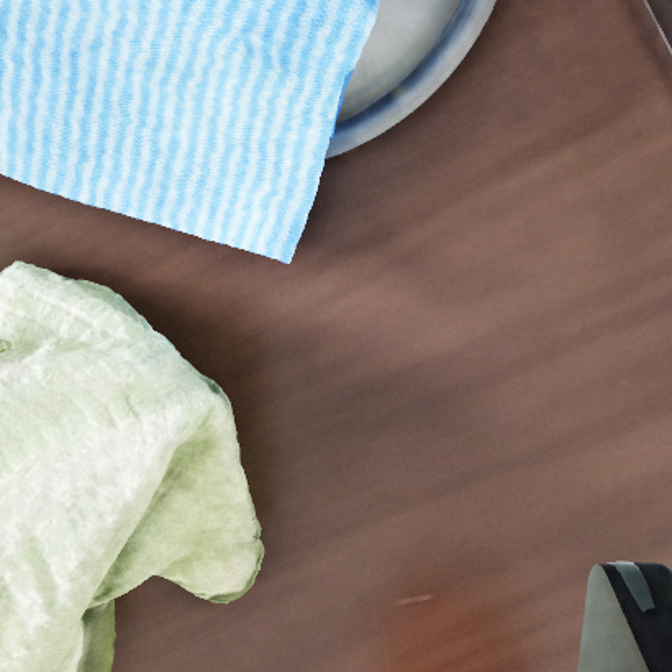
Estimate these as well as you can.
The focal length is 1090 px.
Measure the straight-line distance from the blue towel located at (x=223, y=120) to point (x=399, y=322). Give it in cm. Estimated: 10.8 cm.
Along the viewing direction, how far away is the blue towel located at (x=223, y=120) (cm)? Roughly 36.5 cm.
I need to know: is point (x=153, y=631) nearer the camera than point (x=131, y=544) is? no
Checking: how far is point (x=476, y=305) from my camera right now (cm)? Depth: 41.7 cm.
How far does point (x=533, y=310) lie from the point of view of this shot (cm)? 41.7 cm or so.
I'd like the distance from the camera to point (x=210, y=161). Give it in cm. 38.0 cm or so.
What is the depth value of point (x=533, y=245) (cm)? I'd say 40.5 cm.
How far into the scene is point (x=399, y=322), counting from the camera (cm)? About 42.1 cm from the camera.
